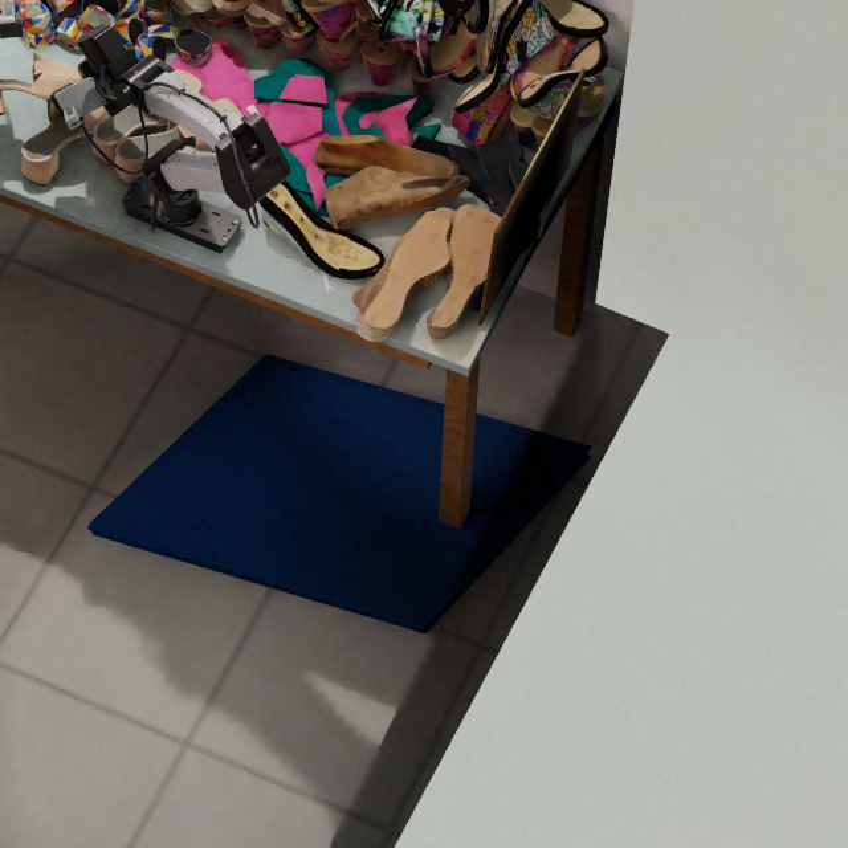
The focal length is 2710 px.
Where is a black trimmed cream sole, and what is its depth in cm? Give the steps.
Location: (335, 252)
Opposite edges: (304, 256), (329, 222)
Span in pixels = sqrt((329 - 304)^2 + (256 - 222)^2) = 42 px
True span: about 7.4 cm
Distance from the camera = focal length * true span / span in pixels = 2710 * 7.4 / 42 = 477.5 cm
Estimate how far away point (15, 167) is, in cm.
461.8
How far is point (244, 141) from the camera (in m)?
4.213
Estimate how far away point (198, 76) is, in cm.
472.7
